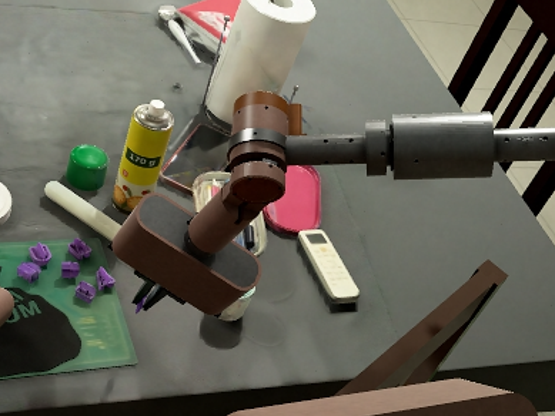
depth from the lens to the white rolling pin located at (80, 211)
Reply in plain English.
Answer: 1.31 meters.
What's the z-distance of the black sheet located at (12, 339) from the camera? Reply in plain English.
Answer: Looks like 1.13 meters.
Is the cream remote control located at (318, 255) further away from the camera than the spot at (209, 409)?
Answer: yes
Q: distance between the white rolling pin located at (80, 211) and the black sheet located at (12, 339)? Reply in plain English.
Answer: It's about 0.24 meters.
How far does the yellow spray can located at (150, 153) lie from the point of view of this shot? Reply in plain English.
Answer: Its depth is about 1.28 meters.
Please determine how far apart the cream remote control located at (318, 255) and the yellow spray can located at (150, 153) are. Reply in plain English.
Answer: 0.30 meters
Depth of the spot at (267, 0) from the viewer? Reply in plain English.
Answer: Depth: 1.47 meters.
